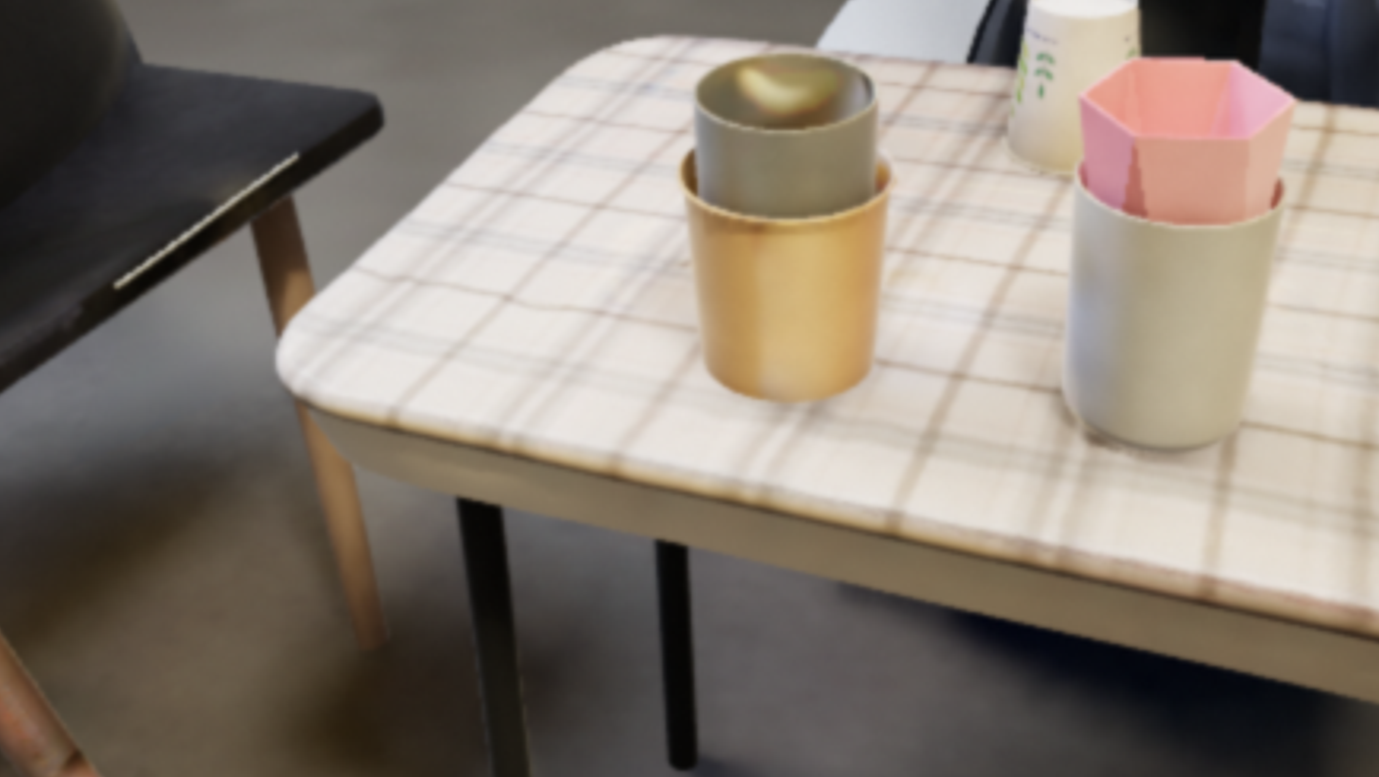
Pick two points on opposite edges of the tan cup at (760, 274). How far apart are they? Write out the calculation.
Real size ≈ 7.7 cm
Endpoints: (691, 276), (883, 273)
Apparent size = √((883 − 691)² + (276 − 273)²) = 192 px
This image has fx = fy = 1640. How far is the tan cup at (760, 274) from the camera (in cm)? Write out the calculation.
Distance = focal length × real size / apparent size = 1640 × 7.7 / 192 = 65.8 cm
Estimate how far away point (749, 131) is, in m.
0.615
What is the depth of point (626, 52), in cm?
101.6
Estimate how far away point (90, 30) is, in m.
1.159
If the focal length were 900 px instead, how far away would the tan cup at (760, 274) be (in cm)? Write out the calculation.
Distance = focal length × real size / apparent size = 900 × 7.7 / 192 = 36.1 cm
